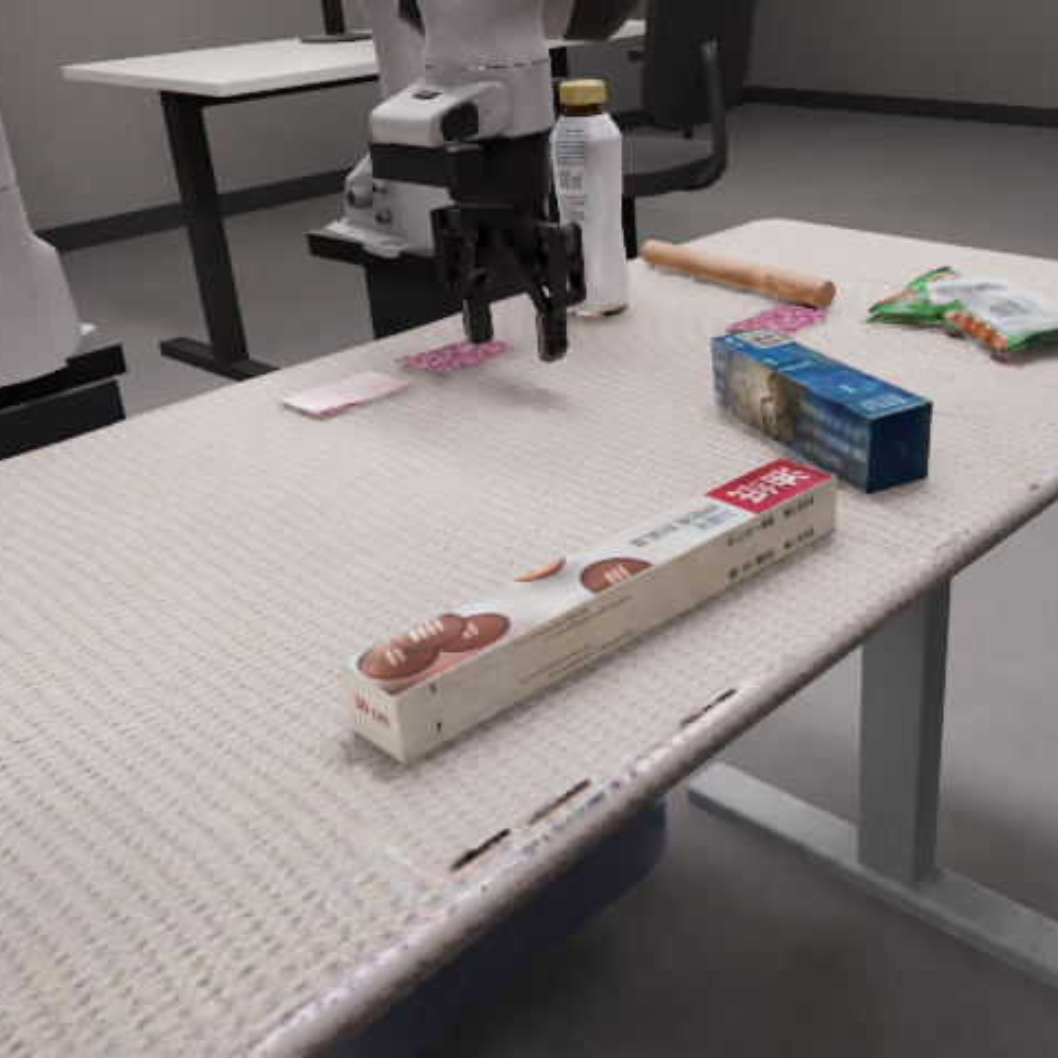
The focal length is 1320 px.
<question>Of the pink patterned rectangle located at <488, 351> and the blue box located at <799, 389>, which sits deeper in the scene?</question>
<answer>the pink patterned rectangle</answer>
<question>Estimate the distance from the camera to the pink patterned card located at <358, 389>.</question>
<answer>102.5 cm</answer>
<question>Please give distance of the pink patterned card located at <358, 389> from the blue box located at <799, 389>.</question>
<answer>37.0 cm</answer>
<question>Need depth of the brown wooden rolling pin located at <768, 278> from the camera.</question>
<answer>120.9 cm</answer>
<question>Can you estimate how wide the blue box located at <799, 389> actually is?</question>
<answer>7.1 cm</answer>
